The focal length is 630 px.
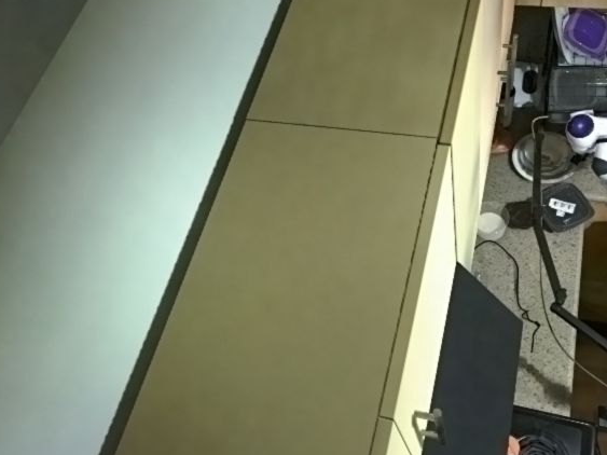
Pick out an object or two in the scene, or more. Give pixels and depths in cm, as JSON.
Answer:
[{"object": "cabinet door", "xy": [466, 151], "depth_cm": 103.3}]

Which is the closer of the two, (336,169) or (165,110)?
(165,110)

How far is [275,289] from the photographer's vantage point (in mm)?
787

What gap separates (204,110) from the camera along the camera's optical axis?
858 mm

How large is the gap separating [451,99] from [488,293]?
45.0 cm

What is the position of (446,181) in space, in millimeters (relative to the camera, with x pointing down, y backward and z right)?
(-63, -845, 195)

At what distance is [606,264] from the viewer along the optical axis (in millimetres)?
2640

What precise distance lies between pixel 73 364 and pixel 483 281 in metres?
1.695

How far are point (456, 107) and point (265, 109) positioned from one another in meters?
0.277

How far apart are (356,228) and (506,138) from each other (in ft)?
5.701

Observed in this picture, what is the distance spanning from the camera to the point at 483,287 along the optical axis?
1.164 m

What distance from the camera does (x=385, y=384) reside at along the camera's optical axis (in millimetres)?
703

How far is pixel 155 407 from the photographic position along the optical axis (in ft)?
2.463

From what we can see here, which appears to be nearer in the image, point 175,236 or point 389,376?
point 389,376

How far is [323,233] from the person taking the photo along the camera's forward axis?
0.809m

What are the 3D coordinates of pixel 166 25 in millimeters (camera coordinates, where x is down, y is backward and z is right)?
(-242, -743, -163)

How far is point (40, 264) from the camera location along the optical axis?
0.608 metres

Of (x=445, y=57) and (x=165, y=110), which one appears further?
(x=445, y=57)
